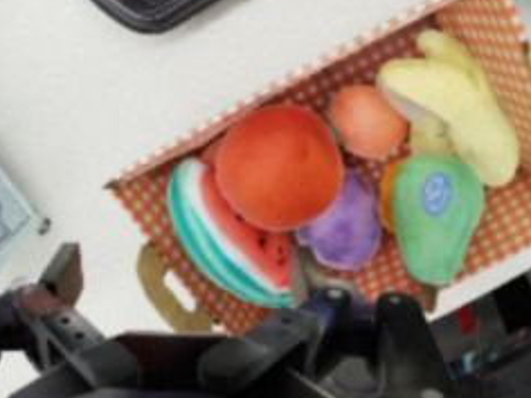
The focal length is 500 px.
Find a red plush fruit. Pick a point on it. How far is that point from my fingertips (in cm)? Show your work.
Where the fingertips would meet: pixel (187, 252), depth ≈ 21.2 cm
Red plush fruit: pixel (264, 160), depth ≈ 27.0 cm
Ahead = object depth - fingertip depth = 27.0 - 21.2 = 5.8 cm
Right of the fingertips ≈ 3.9 cm
Down from the fingertips ≈ -4.0 cm
Distance = √(ahead² + right² + down²) = √(5.8² + 3.9² + (-4.0)²) = 8.1 cm
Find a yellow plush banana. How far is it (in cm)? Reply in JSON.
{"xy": [435, 95], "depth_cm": 27.7}
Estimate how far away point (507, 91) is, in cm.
27.7
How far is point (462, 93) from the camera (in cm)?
27.3
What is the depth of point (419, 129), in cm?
30.9
